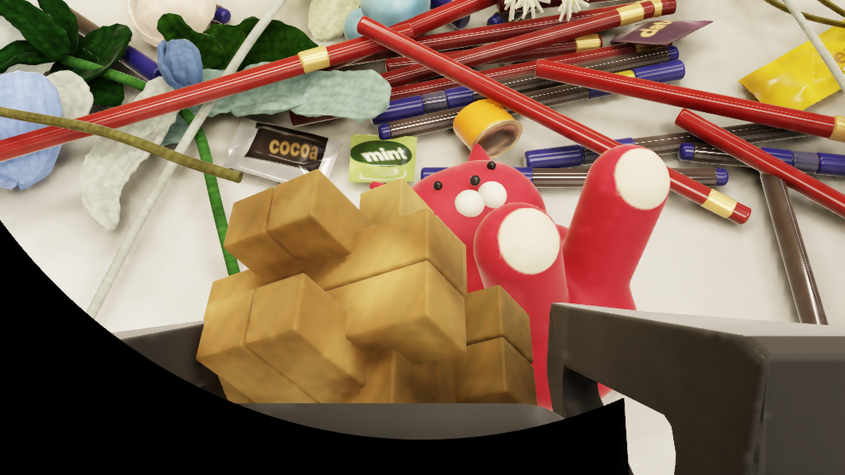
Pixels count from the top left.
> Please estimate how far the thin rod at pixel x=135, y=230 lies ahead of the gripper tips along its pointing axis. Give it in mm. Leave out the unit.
148
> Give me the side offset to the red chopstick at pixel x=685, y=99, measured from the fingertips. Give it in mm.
115 right
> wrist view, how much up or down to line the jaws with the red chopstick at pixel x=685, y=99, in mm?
18 up
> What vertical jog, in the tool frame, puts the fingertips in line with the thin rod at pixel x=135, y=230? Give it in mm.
26 down
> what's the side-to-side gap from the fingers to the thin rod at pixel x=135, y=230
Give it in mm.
103 left
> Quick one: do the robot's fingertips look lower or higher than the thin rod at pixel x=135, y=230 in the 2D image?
lower
